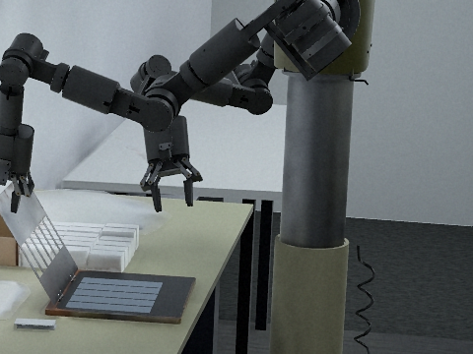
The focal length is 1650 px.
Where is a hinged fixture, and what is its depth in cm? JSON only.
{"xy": [177, 293], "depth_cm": 345.5}
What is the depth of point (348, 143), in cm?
343.0
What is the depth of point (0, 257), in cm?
366.1
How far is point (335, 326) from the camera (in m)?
3.488
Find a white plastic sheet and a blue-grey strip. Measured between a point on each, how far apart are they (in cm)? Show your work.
White plastic sheet: at (9, 299), depth ≈ 339.6 cm
Blue-grey strip: at (94, 304), depth ≈ 335.1 cm
Offset in the image plane ≈ 17.6 cm
Depth offset = 339.6 - 335.1 = 4.5 cm
Total distance = √(offset in the image plane² + depth offset²) = √(17.6² + 4.5²) = 18.2 cm
